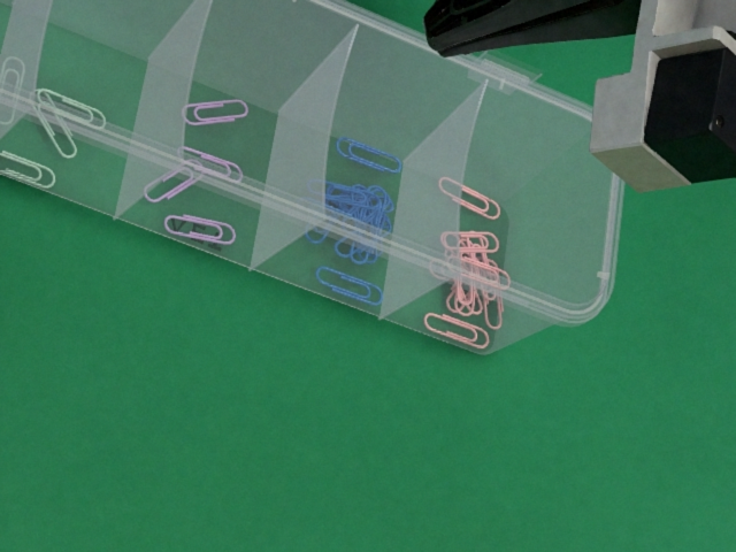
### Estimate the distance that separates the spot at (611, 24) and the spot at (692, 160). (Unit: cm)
8.3

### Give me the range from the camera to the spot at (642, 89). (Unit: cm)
74.3

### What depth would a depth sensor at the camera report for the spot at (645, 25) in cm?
75.0

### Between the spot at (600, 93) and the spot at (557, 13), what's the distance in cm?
6.5

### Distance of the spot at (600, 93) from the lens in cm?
75.3

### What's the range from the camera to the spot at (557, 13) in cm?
81.0

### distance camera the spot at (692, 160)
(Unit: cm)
74.0

